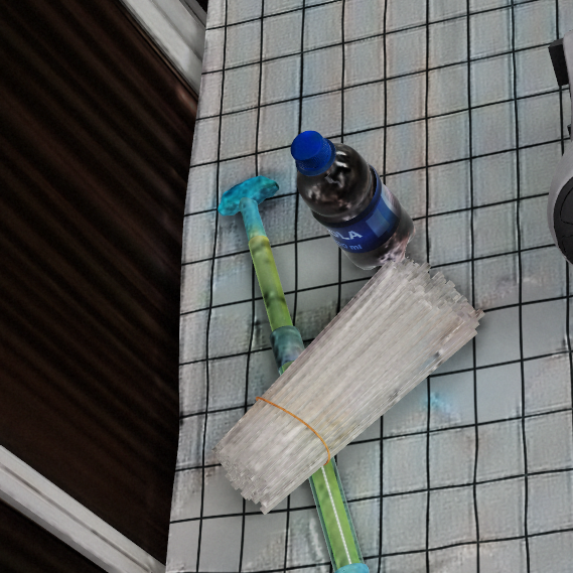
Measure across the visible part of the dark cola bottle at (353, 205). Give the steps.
True span ≈ 5.5 cm
Edge pixels: (326, 228), (383, 183)
Span in the image = √((383 - 326)² + (228 - 183)²) = 73 px
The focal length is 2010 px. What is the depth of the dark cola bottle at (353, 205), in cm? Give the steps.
Depth = focal length × true span / span in the image = 2010 × 5.5 / 73 = 151.4 cm
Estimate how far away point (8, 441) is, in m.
1.439
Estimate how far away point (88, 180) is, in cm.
162.2
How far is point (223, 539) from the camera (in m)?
1.520
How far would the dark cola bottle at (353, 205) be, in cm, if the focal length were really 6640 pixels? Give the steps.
Depth = focal length × true span / span in the image = 6640 × 5.5 / 73 = 500.3 cm
